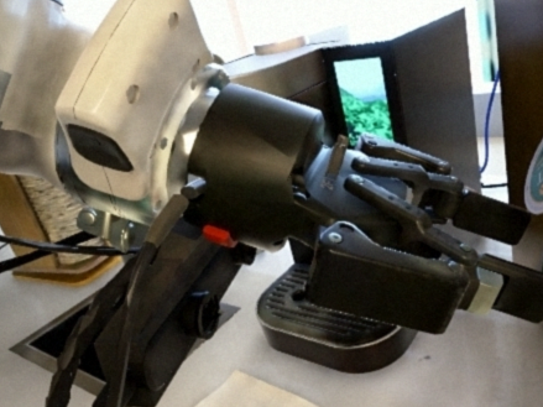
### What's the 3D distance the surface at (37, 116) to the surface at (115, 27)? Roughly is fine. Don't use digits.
seven centimetres

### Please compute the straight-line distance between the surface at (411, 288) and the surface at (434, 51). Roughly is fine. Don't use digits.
forty-two centimetres

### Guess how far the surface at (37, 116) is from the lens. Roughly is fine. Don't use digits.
twenty-one centimetres

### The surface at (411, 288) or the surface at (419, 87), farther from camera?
the surface at (419, 87)

